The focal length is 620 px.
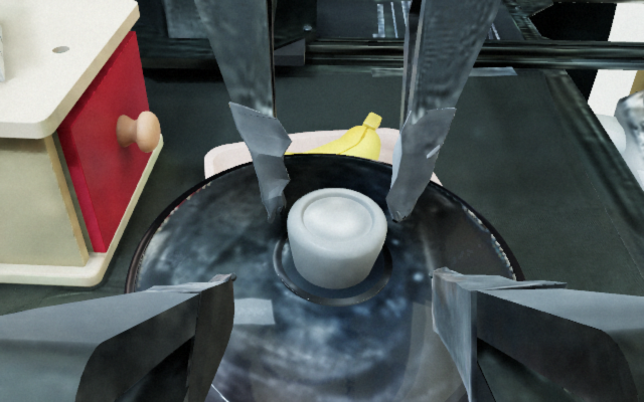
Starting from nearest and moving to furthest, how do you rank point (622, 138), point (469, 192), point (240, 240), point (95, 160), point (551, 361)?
point (551, 361) < point (240, 240) < point (95, 160) < point (469, 192) < point (622, 138)

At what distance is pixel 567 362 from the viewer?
0.080 meters

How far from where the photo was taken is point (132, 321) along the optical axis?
84 millimetres

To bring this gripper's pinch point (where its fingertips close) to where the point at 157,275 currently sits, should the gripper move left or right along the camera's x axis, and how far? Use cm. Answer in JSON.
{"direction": "left", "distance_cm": 4.8}

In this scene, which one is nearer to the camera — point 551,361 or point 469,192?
point 551,361

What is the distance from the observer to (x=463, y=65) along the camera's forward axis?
0.523ft

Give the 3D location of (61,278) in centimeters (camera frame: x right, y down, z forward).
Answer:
(-14.3, 4.3, 33.9)

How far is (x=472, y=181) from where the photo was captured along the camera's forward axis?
425 millimetres

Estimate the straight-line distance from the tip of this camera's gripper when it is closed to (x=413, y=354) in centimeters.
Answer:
2.8

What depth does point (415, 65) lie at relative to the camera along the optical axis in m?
0.164

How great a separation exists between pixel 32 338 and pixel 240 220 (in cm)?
11.3

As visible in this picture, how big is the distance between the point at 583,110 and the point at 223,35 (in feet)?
1.392

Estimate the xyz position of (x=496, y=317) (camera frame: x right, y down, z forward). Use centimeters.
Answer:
(3.0, 2.0, 10.6)

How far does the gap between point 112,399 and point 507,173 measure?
0.393 m

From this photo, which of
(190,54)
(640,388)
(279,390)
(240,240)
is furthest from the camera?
(190,54)

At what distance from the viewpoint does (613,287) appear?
0.347m

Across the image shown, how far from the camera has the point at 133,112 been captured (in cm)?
38.6

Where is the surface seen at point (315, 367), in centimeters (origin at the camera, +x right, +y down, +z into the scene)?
(-0.2, 4.0, 14.8)

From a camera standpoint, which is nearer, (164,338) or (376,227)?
(164,338)

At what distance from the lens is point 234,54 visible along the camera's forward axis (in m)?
0.158

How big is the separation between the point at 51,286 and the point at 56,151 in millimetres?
84

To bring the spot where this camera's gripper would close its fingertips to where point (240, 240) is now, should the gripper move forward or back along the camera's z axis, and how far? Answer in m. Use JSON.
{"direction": "forward", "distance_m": 0.033}

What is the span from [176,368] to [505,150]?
38.4cm

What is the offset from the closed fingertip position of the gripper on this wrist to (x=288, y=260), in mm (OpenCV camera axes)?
(-12, -3, 27)

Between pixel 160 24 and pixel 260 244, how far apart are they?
0.415 m

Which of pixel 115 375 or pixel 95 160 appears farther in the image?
pixel 95 160

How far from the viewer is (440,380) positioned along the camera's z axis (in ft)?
0.490
